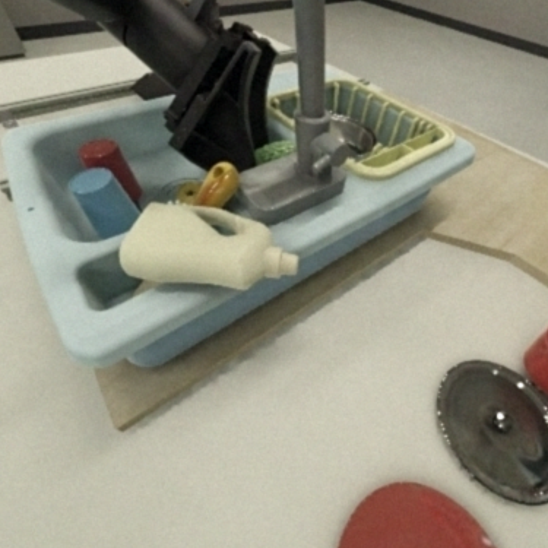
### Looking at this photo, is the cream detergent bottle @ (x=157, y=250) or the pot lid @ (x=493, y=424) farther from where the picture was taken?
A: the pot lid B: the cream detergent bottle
A: the pot lid

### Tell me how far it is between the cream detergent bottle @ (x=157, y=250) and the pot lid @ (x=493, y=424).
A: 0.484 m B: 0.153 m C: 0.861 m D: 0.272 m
D: 0.272 m

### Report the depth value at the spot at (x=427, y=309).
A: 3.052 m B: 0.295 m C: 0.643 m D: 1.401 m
B: 0.295 m

